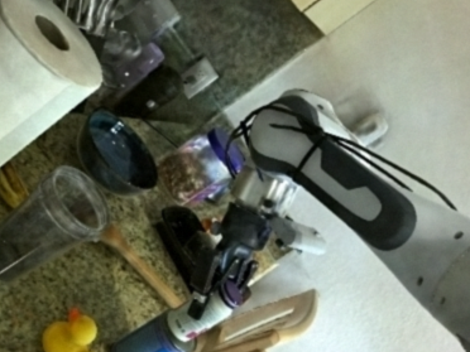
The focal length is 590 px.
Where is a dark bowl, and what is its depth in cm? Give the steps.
Pixel: (111, 145)
Opposite edges: (83, 124), (148, 190)
Size in pixels = sqrt((148 - 83)**2 + (190 - 124)**2) = 93 px
Actual size ~ 17.7 cm
Distance from the camera = focal length * actual size / size in pixels = 590 * 17.7 / 93 = 112.3 cm
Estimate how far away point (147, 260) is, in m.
1.130
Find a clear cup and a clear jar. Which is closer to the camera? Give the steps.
Clear cup: at (12, 255), depth ~ 75.5 cm
Clear jar: at (177, 176), depth ~ 135.0 cm
Comparison: 75.5 < 135.0
Closer to the camera: clear cup
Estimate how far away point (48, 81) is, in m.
0.619
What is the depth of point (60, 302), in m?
0.860
